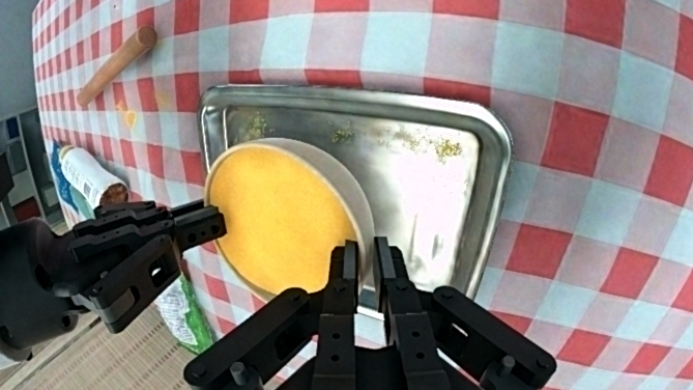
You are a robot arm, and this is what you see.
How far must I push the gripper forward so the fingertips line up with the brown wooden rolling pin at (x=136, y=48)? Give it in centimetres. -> 15.0 cm
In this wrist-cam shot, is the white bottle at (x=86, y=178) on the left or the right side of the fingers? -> left
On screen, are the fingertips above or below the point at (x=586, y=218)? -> below
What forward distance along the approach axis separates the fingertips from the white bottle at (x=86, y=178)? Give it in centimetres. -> 19.9 cm
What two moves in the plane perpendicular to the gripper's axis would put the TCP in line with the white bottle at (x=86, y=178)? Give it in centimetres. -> left: 39.9 cm / down: 2.2 cm
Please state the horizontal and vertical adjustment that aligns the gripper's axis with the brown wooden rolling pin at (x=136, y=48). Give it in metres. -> left: 0.224 m / up: 0.134 m
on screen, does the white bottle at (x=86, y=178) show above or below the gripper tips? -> above
